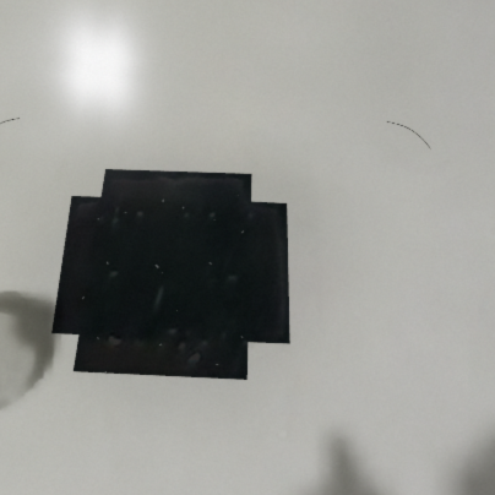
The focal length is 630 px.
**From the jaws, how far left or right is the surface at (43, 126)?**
12.3 cm to the left

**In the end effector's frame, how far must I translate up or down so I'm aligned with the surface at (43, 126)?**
3.6 cm down

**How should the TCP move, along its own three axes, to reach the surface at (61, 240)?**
9.8 cm to the left; 9.6 cm down; 31.0 cm forward

